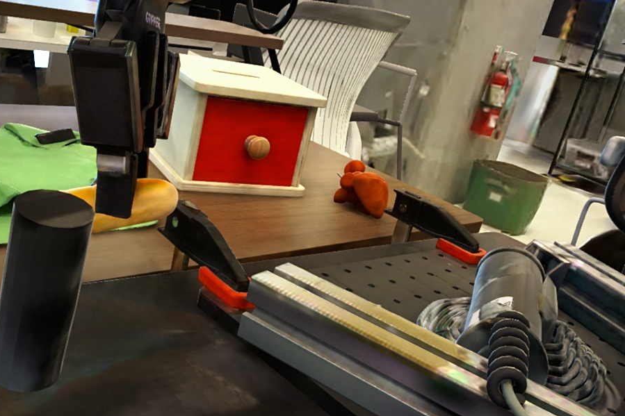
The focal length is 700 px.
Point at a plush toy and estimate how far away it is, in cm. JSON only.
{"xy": [371, 193], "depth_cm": 74.0}
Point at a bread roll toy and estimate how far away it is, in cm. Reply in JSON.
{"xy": [158, 206], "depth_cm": 40.2}
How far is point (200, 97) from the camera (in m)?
0.67
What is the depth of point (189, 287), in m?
0.48
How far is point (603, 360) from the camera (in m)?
0.49
